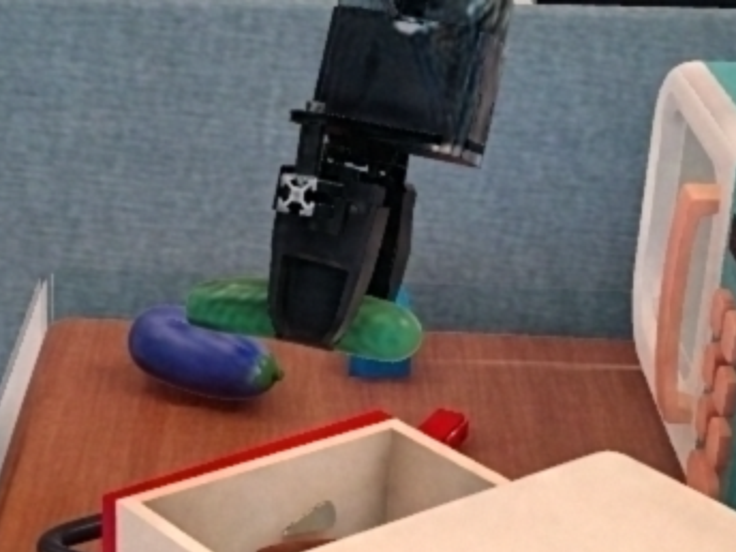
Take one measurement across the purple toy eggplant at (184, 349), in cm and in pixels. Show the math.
True size ≈ 7.0 cm
Edge pixels: (132, 325), (269, 389)
Size in pixels = √((269 − 132)² + (389 − 325)²) = 151 px
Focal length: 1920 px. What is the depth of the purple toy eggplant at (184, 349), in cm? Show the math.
Distance = focal length × true size / size in pixels = 1920 × 7.0 / 151 = 89.0 cm
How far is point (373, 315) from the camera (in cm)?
55.3
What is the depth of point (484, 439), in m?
0.84
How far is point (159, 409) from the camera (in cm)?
85.9
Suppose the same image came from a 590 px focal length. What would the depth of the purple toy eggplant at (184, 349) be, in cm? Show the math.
Distance = focal length × true size / size in pixels = 590 × 7.0 / 151 = 27.4 cm
